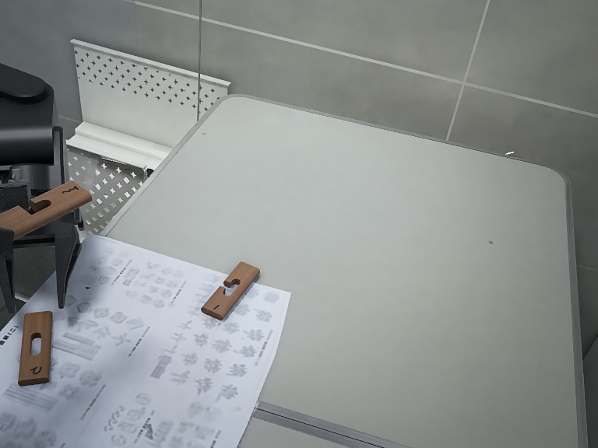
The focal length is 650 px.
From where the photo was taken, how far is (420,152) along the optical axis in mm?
1057

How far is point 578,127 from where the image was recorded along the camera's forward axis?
3.492 ft

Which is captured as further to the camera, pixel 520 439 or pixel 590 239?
pixel 590 239

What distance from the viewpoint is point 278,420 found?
0.65 meters

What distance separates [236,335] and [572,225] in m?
0.53

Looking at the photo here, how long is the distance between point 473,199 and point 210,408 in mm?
525

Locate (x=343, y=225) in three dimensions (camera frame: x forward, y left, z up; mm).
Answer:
(891, -61, -3)

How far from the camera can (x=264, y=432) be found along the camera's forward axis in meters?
0.64

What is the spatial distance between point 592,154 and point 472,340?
1.653 ft

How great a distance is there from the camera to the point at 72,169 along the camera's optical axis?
104.4cm

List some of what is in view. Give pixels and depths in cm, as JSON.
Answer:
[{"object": "wooden burr stick", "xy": [35, 364], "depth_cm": 65.2}]

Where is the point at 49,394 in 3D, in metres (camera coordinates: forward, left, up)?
(0.639, 0.246, -0.168)

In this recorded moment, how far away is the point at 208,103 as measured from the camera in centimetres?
124.3

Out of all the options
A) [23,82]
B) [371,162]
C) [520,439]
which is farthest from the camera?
[371,162]

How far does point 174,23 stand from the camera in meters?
1.19

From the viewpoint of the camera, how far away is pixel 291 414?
2.143ft

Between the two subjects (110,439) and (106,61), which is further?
(106,61)

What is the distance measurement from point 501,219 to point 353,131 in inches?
11.41
